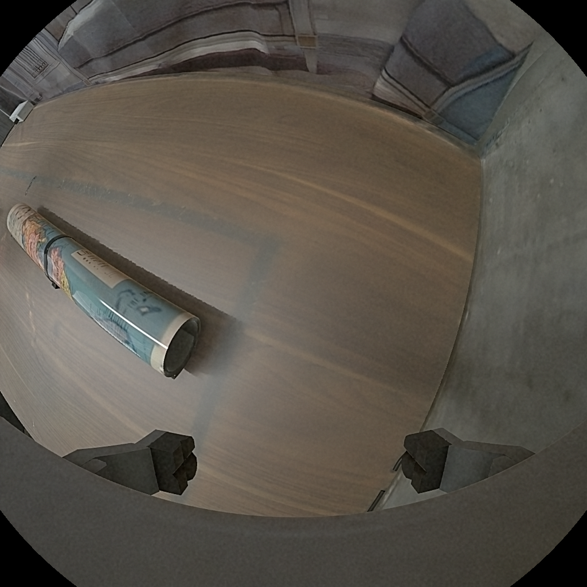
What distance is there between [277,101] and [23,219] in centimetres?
43.5

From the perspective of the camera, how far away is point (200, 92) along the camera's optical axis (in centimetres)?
29.1

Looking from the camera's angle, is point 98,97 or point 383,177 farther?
point 98,97

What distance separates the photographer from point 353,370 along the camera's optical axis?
235mm

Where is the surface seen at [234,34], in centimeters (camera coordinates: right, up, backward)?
(-8.9, 38.7, -22.3)

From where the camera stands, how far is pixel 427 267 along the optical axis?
245mm

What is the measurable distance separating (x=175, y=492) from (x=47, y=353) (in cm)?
39.4

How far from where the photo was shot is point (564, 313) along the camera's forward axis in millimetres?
106

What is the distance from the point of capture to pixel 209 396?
9.32 inches

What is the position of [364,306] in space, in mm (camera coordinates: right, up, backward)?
(71, -13, -243)

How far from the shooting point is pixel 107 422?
235 millimetres

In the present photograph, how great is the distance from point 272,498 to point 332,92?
1.758ft

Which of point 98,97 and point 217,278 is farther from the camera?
point 98,97

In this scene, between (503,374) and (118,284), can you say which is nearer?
(503,374)

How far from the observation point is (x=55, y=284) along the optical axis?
23.2 centimetres

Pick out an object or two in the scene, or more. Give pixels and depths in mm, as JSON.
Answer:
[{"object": "rolled map", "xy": [105, 302], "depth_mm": 190}]

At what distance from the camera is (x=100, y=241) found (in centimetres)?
26.4

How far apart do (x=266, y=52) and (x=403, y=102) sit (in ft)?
0.683
